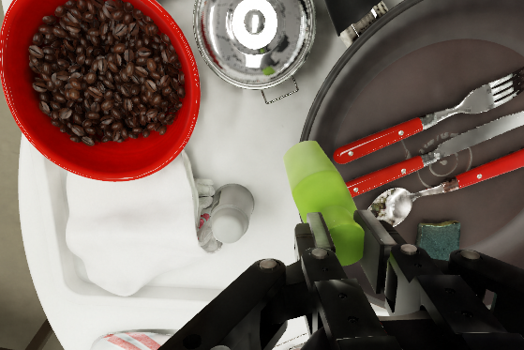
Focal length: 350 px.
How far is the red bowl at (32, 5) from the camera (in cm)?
28.6
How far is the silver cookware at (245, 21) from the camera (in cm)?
27.7
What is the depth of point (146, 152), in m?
0.329
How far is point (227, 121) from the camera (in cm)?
34.7
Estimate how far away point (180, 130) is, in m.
0.307
